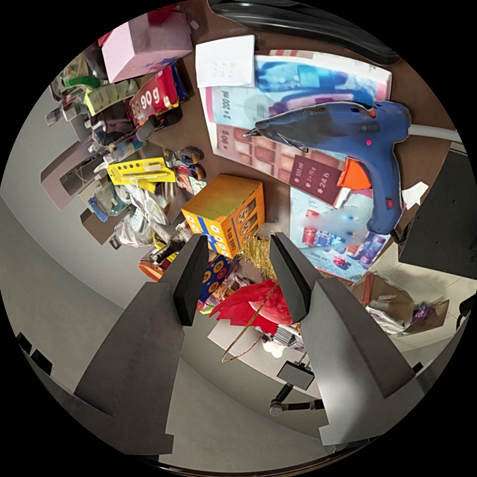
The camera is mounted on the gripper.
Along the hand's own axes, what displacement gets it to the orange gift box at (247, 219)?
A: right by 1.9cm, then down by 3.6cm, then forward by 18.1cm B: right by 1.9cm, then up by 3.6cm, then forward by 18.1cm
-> A: right by 1.9cm, then down by 3.6cm, then forward by 18.1cm
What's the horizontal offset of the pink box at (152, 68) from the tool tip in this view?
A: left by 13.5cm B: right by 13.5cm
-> A: left by 13.5cm
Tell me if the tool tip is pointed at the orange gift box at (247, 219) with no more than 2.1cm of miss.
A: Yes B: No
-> B: No
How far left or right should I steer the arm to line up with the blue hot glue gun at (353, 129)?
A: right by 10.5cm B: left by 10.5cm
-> A: right by 10.5cm
